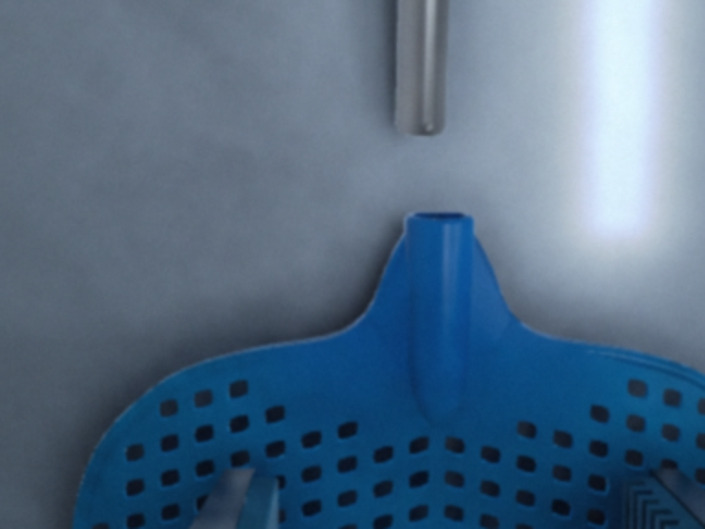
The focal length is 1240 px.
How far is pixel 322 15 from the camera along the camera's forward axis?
5.89 inches

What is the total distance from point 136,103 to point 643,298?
6.7cm

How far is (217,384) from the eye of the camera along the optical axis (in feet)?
0.49

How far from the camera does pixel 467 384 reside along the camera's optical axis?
151 mm

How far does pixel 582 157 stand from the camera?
0.15 m

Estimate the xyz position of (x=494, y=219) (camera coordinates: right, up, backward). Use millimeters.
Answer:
(18, 6, -153)

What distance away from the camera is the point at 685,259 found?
15.4 centimetres

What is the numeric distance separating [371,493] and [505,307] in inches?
1.12

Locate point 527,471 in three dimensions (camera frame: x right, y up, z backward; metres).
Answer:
(0.022, -0.026, -0.158)

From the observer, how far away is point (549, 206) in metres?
0.15

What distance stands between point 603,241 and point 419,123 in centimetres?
2.8

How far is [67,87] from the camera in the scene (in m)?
0.15

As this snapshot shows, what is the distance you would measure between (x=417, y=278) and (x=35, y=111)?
5.1 centimetres

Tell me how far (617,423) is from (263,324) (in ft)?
0.15

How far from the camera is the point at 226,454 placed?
0.501 feet

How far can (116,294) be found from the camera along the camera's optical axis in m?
0.15

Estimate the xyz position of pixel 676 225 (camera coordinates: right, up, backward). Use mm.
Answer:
(40, 5, -154)
